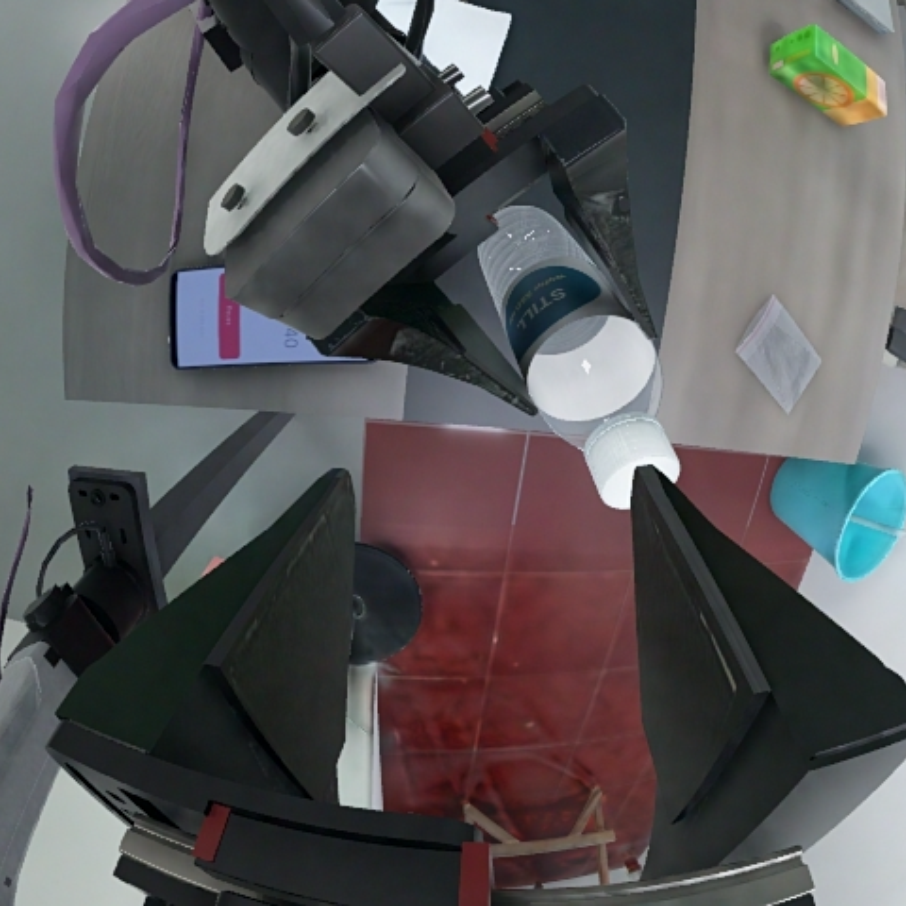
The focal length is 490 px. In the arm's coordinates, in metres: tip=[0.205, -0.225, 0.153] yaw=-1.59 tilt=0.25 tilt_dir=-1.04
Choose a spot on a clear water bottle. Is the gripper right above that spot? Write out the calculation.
Clear water bottle: pixel (593, 352)
Spot straight below the gripper: (434, 367)
Error right in the image ~ 0.051 m
Error up in the image ~ 0.030 m
Image right, in the arm's axes = (cos(yaw), sin(yaw)) = (cos(-1.59), sin(-1.59)) = (-0.019, -1.000)
Image up, in the arm's axes = (-sin(yaw), cos(yaw)) = (1.000, -0.019)
Move = error right * image right + error up * image up = 0.051 * (-0.019, -1.000) + 0.030 * (1.000, -0.019) = (0.029, -0.052) m
Goal = tip + move = (0.205, -0.225) + (0.029, -0.052) = (0.234, -0.277) m
Distance to move = sqrt(0.029**2 + (-0.052)**2) = 0.060 m
Lined up (within 0.02 m)? 0.060 >= 0.02, so no
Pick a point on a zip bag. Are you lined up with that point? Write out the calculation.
Zip bag: pixel (788, 344)
Spot straight below the gripper: (434, 367)
Error right in the image ~ 0.322 m
Error up in the image ~ 0.021 m
Image right, in the arm's axes = (cos(yaw), sin(yaw)) = (cos(-1.59), sin(-1.59)) = (-0.019, -1.000)
Image up, in the arm's axes = (-sin(yaw), cos(yaw)) = (1.000, -0.019)
Move = error right * image right + error up * image up = 0.322 * (-0.019, -1.000) + 0.021 * (1.000, -0.019) = (0.015, -0.322) m
Goal = tip + move = (0.205, -0.225) + (0.015, -0.322) = (0.220, -0.547) m
Distance to move = sqrt(0.015**2 + (-0.322)**2) = 0.322 m
Lined up (within 0.02 m)? 0.322 >= 0.02, so no
